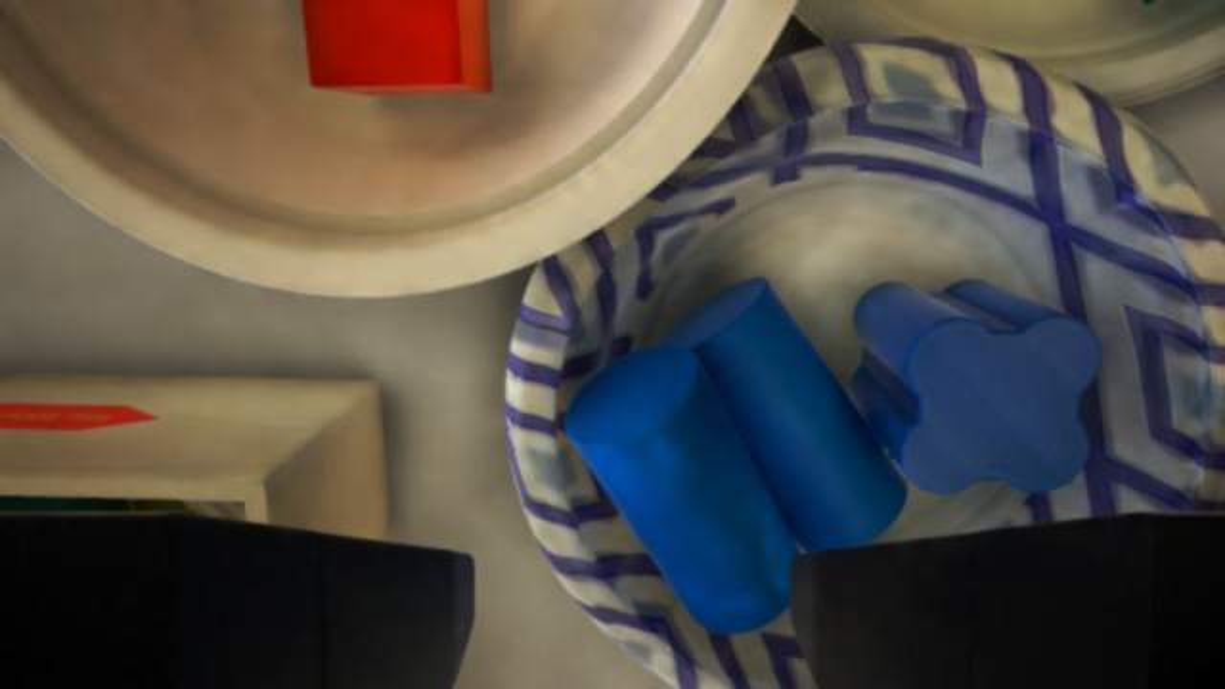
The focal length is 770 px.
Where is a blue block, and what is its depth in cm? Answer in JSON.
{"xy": [982, 349], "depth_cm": 14.6}
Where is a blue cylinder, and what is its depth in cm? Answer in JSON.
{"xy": [659, 429], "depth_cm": 13.9}
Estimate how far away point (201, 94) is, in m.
0.157
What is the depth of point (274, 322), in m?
0.198
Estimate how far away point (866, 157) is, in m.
0.166
